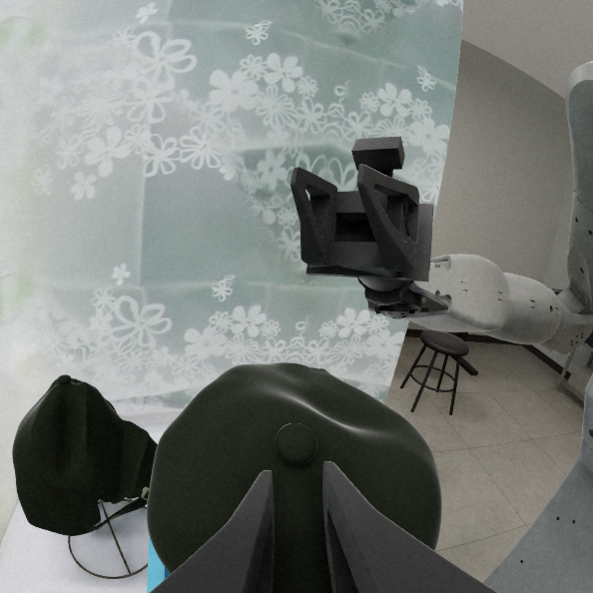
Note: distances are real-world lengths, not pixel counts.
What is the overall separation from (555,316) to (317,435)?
20.04 inches

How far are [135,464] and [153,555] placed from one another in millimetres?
104

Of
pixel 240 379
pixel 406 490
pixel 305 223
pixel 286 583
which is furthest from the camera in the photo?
pixel 305 223

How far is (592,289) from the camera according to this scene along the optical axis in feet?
1.432

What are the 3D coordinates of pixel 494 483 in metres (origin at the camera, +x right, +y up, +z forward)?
(1.045, -0.928, 1.472)

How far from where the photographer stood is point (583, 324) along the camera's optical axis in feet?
1.604

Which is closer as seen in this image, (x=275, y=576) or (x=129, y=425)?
(x=275, y=576)

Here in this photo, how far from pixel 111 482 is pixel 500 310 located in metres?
0.476

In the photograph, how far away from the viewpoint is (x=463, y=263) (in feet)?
1.248

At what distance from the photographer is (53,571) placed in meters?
0.277

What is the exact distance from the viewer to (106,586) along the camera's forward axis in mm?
284

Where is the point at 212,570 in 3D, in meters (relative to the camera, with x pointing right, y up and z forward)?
(-0.015, -0.046, 0.047)

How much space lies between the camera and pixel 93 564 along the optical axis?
30.8cm

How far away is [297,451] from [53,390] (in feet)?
0.929

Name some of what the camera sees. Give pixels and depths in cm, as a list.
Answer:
- black cap [50,457]: 24.0 cm

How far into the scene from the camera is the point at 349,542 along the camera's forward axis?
5.6 centimetres

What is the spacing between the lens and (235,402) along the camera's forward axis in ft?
0.444

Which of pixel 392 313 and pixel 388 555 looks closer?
pixel 388 555
